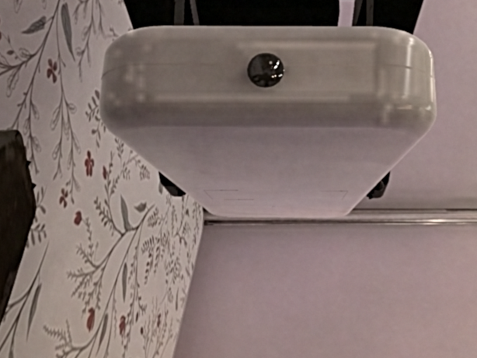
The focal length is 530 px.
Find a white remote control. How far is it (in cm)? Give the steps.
Position in the image: (207, 121)
Edges: (99, 115), (435, 117)
Apparent size = √((435 − 99)² + (117 − 115)²) = 336 px
Real size ≈ 5.1 cm
Depth = focal length × real size ÷ apparent size = 530 × 5.1 ÷ 336 = 8.0 cm
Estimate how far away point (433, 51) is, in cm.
78.4
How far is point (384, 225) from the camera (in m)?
0.897
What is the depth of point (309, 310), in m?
0.723
